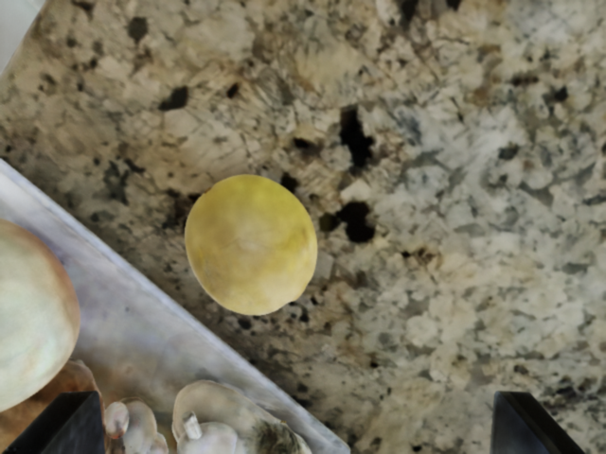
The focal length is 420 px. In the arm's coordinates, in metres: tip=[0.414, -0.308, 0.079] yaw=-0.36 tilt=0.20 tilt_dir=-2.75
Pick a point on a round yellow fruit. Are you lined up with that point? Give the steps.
Round yellow fruit: at (229, 231)
Going straight down, the gripper lands at: (333, 243)
Offset right in the image ~ -0.038 m
Offset up in the image ~ 0.021 m
Image right, in the arm's axes = (cos(yaw), sin(yaw)) = (cos(-0.36), sin(-0.36)) = (0.936, -0.352)
Image up, in the arm's axes = (-sin(yaw), cos(yaw)) = (0.352, 0.936)
Move = offset right * image right + offset up * image up = -0.038 * (0.936, -0.352) + 0.021 * (0.352, 0.936) = (-0.028, 0.033) m
Goal = tip + move = (0.414, -0.308) + (-0.028, 0.033) = (0.386, -0.275) m
Distance to move = sqrt((-0.028)**2 + 0.033**2) = 0.043 m
Lined up (within 0.02 m)? 0.043 >= 0.02, so no
